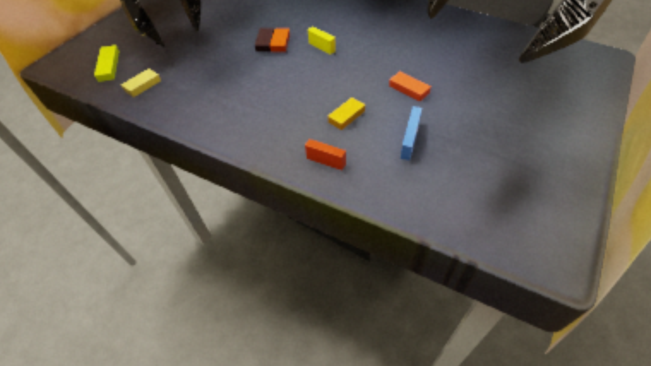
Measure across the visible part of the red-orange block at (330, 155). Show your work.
Real size ≈ 6.2 cm
Endpoints: (305, 147), (345, 161)
Size in the image = √((345 - 305)² + (161 - 147)²) = 42 px
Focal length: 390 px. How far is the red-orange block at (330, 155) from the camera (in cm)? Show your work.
Depth = focal length · real size / size in the image = 390 · 6.2 / 42 = 57.6 cm
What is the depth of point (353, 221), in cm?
51.8
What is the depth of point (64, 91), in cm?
68.6
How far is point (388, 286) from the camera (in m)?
1.24
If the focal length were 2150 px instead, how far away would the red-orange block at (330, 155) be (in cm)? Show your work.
Depth = focal length · real size / size in the image = 2150 · 6.2 / 42 = 317.4 cm
